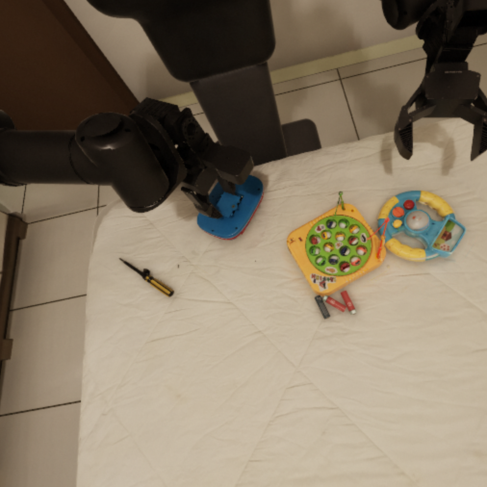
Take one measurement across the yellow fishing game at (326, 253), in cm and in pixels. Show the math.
Physical size ≈ 17.3 cm
Endpoints: (300, 269), (371, 228)
Apparent size = √((371 - 300)² + (269 - 228)²) = 82 px
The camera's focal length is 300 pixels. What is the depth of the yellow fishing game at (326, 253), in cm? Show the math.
Distance = focal length · physical size / apparent size = 300 · 17.3 / 82 = 63.3 cm
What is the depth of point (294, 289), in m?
0.640
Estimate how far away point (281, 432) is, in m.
0.559
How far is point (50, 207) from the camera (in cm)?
163.7
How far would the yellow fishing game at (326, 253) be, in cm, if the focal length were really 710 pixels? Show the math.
Distance = focal length · physical size / apparent size = 710 · 17.3 / 82 = 149.8 cm
